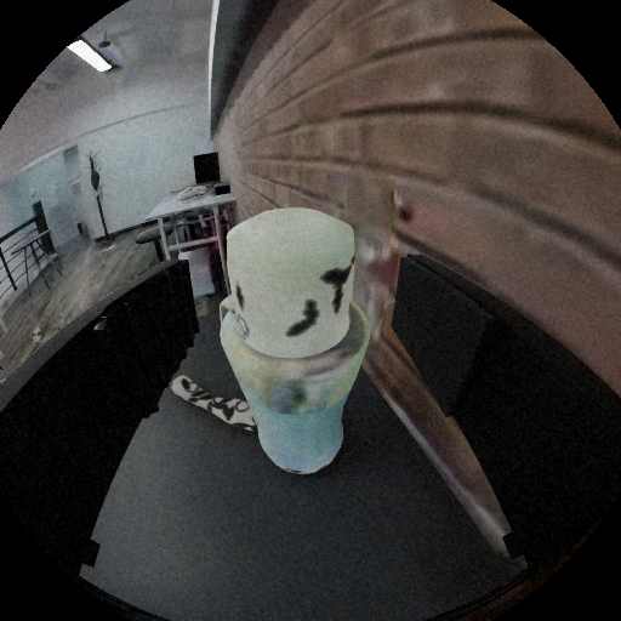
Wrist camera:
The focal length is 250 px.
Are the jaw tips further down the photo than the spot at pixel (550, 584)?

No.

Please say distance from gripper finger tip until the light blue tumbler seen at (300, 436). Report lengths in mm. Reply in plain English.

Distance from the fingertips to the light blue tumbler seen at (300, 436): 121 millimetres.

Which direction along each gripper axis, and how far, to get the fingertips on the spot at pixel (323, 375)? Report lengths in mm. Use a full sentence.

The TCP reaches the spot at pixel (323, 375) after a tool-frame translation of 12 millimetres to the right, 45 millimetres down and 11 millimetres forward.

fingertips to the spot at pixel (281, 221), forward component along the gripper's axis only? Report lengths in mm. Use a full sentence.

The approach depth from the fingertips to the spot at pixel (281, 221) is about 29 millimetres.

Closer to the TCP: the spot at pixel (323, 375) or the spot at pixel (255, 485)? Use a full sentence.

For the spot at pixel (323, 375) versus the spot at pixel (255, 485), the item nearer the tool tip is the spot at pixel (323, 375).

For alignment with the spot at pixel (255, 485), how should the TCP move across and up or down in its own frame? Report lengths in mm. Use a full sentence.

The alignment correction needed for the spot at pixel (255, 485) in the gripper frame is 47 millimetres to the left and 210 millimetres down.

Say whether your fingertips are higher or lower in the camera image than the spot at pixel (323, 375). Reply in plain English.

In the camera image, the fingertips appear higher than the spot at pixel (323, 375).

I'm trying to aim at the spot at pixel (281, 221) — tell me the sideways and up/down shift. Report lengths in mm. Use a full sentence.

The gripper is lined up with the spot at pixel (281, 221) once it moves 5 millimetres to the left and 22 millimetres up.

